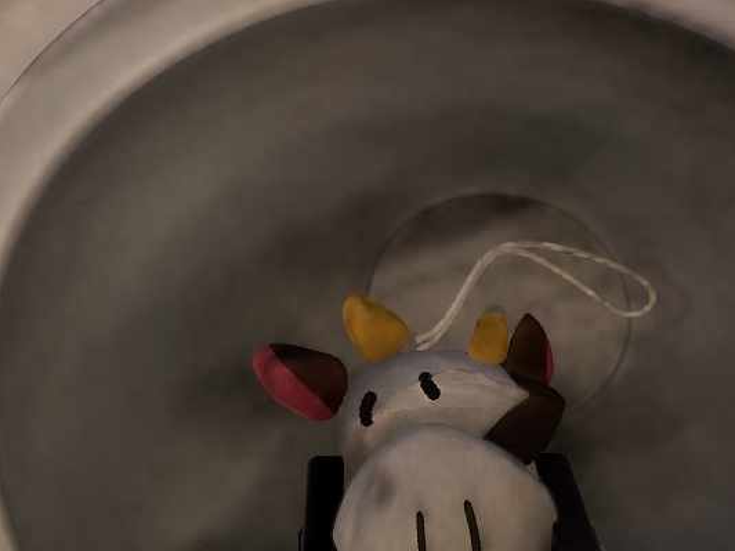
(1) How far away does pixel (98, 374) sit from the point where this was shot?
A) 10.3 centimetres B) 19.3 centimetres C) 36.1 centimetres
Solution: B)
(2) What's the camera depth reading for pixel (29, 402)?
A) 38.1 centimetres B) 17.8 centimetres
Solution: B)
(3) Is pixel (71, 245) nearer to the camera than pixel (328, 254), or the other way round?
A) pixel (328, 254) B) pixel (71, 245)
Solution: B)
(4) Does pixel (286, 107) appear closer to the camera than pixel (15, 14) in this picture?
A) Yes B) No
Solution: B)
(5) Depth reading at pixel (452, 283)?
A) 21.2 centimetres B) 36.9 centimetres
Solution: A)
